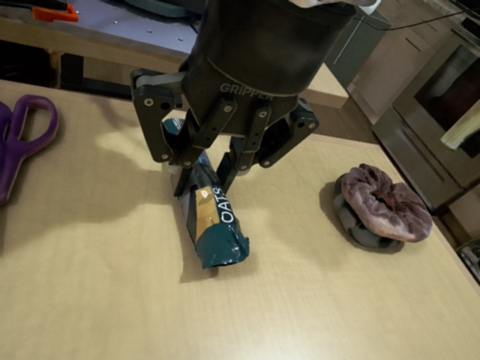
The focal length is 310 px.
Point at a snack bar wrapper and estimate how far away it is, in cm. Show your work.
Location: (201, 211)
Endpoints: (186, 221), (229, 202)
Size in pixels = √((229 - 186)² + (221 - 202)²) = 47 px
Real size ≈ 3.8 cm
Distance = focal length × real size / size in pixels = 310 × 3.8 / 47 = 25.1 cm
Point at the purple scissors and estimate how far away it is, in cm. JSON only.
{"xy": [8, 172], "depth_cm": 22.0}
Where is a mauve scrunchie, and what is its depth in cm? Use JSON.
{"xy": [414, 226], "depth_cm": 31.7}
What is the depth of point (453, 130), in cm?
171.8
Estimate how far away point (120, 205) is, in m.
0.248
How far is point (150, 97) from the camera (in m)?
0.178
